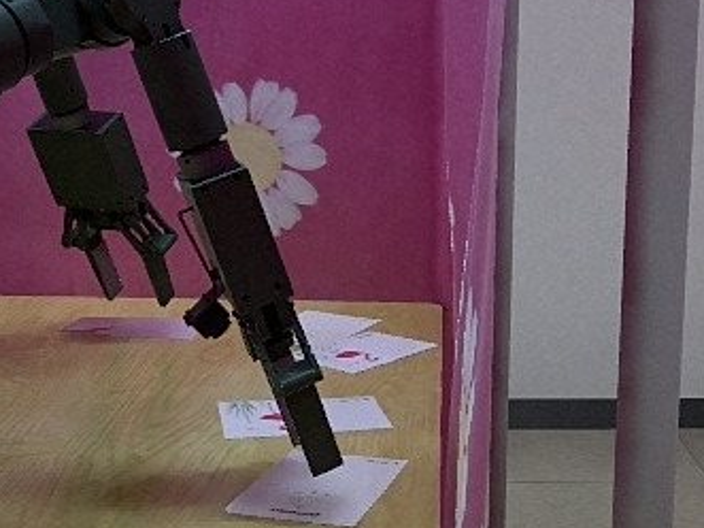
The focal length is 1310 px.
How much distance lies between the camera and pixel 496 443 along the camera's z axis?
1.644 m

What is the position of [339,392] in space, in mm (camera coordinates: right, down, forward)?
(-11, 117, 1202)

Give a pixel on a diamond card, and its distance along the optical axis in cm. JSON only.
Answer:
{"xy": [311, 497], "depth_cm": 94.5}

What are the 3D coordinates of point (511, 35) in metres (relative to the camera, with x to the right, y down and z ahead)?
(0.190, -0.272, 1.545)

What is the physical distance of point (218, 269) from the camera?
90.9 cm

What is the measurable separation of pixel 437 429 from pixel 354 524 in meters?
0.223

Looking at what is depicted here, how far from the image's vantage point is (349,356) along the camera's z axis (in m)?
1.321

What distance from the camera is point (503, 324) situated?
1613mm

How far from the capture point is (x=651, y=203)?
0.431 m

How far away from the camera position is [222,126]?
35.19 inches

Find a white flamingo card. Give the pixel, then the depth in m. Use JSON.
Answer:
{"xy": [352, 358], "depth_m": 1.314}

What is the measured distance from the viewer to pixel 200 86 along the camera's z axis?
881 mm

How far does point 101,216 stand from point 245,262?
52.9cm

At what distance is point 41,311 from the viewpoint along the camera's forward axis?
1.517 m
